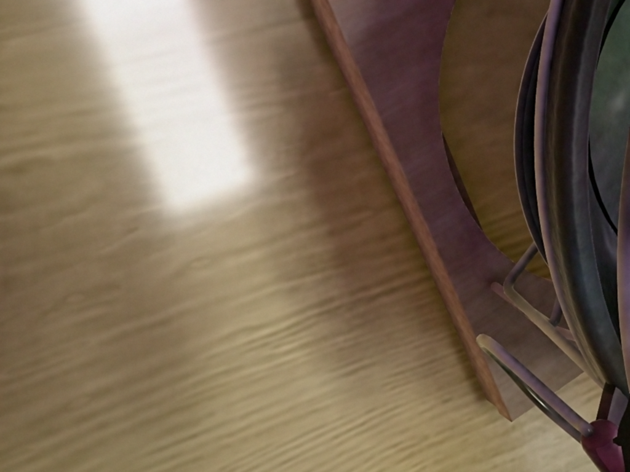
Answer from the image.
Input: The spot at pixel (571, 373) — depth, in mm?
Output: approximately 336 millimetres
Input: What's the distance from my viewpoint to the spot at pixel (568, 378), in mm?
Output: approximately 336 millimetres
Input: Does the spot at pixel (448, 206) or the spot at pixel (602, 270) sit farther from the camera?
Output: the spot at pixel (448, 206)
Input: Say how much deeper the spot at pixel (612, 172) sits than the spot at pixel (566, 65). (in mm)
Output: approximately 84 millimetres
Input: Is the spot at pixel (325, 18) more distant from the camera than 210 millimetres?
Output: yes
